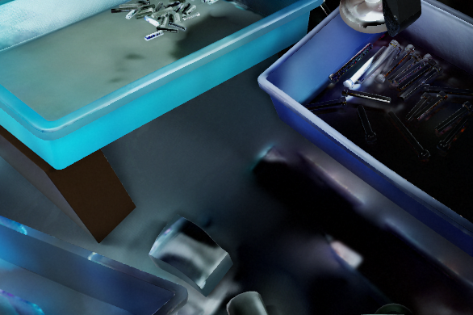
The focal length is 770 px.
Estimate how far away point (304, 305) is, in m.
0.735
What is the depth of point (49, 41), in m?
0.893
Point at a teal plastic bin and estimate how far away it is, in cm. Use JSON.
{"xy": [34, 67], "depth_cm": 84.7}
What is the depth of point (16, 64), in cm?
85.3
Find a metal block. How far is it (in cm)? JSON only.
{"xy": [190, 241], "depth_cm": 77.0}
